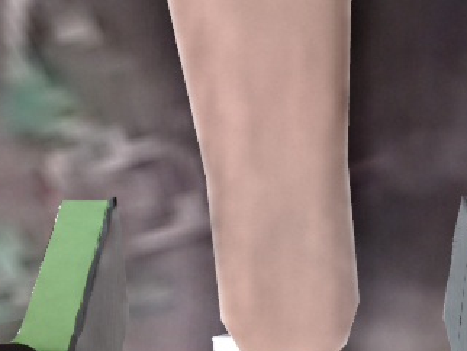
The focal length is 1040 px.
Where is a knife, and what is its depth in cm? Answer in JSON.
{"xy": [277, 110], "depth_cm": 15.7}
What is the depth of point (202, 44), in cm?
15.1
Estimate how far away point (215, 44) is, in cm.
15.0
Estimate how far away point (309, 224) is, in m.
0.17
